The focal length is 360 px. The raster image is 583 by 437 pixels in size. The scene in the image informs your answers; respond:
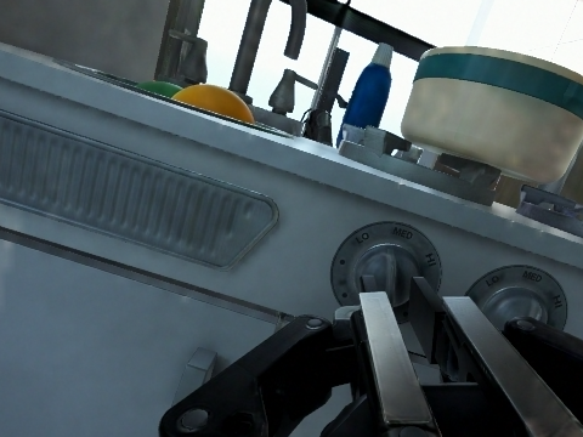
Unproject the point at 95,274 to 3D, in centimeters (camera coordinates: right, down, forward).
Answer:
(-10.4, 3.0, 20.4)

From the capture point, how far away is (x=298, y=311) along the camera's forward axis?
19.7cm

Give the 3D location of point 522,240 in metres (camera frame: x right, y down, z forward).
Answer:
(0.118, 0.012, 0.170)

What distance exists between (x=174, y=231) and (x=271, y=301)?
6.3 cm

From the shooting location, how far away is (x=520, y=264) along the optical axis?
0.582ft

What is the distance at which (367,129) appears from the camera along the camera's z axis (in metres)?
0.24

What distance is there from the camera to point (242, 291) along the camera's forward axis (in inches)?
7.81

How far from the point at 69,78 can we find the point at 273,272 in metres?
0.13

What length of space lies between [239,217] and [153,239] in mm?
47

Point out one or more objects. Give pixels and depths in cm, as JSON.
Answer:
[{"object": "cream bowl", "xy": [497, 96], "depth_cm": 19.4}]

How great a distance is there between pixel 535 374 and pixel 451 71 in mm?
190

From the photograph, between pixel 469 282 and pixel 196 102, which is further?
pixel 196 102

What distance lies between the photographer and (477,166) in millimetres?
226

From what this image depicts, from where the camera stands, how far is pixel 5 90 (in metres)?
0.19

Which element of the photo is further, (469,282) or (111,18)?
(111,18)

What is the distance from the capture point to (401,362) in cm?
8.1

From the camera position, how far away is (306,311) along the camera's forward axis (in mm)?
197

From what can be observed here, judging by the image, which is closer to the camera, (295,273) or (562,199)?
(295,273)
